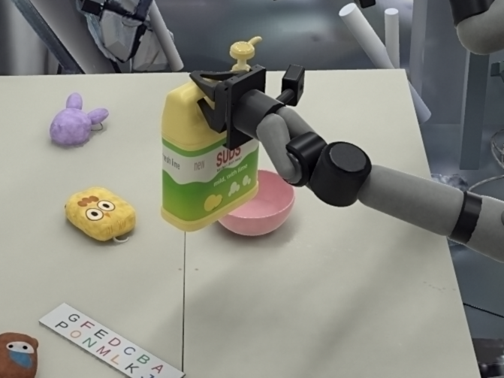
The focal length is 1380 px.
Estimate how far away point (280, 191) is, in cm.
216.3
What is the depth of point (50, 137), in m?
2.358
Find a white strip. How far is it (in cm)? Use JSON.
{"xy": [135, 366], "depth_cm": 185.7}
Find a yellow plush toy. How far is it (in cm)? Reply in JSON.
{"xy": [92, 213], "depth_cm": 209.8}
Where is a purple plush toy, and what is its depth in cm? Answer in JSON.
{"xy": [67, 127], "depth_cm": 231.4}
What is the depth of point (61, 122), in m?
2.320
